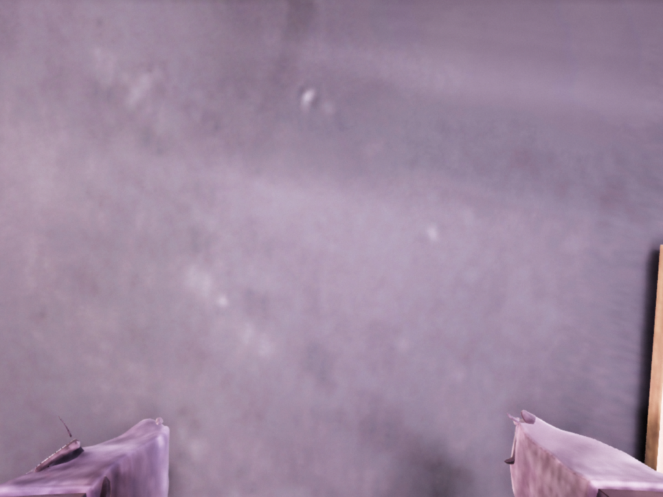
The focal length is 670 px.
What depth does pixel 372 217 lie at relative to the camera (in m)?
0.14

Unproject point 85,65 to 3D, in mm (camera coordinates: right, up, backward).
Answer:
(-50, 37, -134)

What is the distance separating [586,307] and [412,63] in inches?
2.43

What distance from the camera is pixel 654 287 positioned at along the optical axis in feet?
0.45

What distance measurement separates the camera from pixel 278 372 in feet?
0.45

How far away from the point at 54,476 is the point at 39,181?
0.07 meters

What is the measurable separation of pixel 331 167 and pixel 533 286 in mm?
48

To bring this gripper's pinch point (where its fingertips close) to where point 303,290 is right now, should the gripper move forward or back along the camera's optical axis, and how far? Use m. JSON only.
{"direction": "forward", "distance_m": 0.028}

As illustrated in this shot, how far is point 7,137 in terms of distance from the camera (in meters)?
0.14

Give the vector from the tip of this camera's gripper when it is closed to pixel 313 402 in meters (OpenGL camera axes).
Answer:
(-0.005, -0.003, -0.029)

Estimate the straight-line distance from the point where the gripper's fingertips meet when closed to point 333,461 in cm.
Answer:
3.3

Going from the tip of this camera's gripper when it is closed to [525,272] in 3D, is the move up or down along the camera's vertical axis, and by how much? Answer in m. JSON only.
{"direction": "up", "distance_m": 0.024}

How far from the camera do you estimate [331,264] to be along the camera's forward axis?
0.14 m

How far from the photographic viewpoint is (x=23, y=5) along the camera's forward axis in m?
0.13

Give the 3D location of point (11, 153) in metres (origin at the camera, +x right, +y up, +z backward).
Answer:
(-0.065, 0.019, -0.135)

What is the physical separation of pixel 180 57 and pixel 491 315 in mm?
82

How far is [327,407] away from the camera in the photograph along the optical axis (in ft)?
0.45

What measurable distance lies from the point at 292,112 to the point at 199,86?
19 mm

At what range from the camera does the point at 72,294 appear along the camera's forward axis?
137mm

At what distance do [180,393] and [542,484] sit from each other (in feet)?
0.25

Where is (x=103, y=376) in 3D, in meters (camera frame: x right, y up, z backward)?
(-0.047, -0.026, -0.137)

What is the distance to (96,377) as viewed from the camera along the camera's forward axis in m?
0.14
